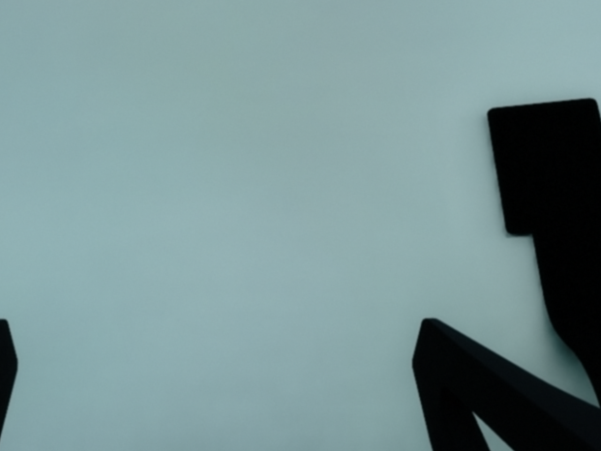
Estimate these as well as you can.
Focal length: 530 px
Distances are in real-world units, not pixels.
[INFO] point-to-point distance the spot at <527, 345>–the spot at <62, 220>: 7 inches.
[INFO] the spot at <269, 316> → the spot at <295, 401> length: 1 inch.
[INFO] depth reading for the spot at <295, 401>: 7 inches.
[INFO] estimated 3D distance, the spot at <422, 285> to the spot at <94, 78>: 6 inches.
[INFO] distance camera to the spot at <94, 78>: 8 inches.
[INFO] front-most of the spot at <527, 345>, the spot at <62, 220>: The spot at <527, 345>.
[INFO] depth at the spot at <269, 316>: 7 inches.
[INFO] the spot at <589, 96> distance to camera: 8 inches.
